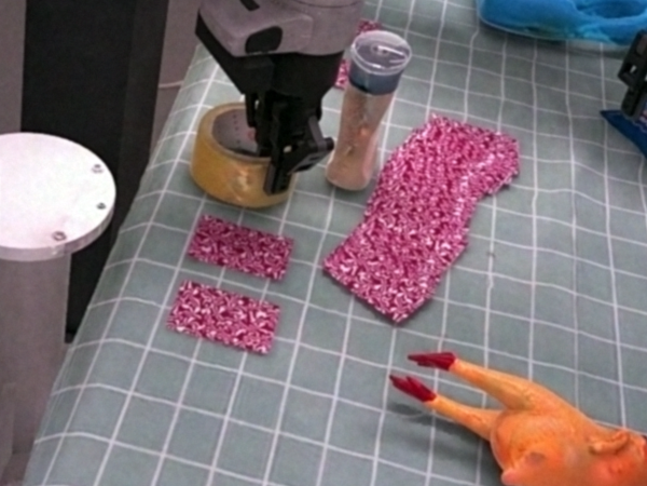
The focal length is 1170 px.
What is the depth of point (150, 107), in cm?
161.2
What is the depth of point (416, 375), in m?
0.952
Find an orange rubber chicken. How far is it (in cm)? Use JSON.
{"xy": [559, 433], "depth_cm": 84.2}
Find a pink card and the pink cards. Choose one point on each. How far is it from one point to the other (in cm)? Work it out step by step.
Pink card: at (198, 316), depth ≈ 96.2 cm
Pink cards: at (403, 223), depth ≈ 109.7 cm
Offset in the image plane ≈ 19.5 cm
Depth offset = 109.7 - 96.2 = 13.5 cm
Straight-line distance = √(offset in the image plane² + depth offset²) = √(19.5² + 13.5²) = 23.7 cm
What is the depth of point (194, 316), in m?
0.962
